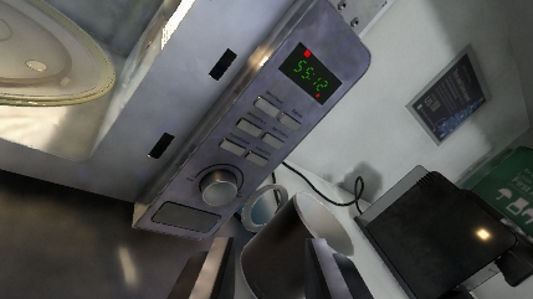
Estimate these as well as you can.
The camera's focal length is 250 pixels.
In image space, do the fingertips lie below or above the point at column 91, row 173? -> below
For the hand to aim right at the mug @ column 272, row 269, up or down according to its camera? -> down
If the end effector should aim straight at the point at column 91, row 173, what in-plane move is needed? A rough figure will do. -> left 15 centimeters; up 0 centimeters
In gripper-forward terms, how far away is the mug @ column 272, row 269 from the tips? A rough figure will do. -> 17 centimeters
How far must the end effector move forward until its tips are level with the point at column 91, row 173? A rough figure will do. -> 12 centimeters
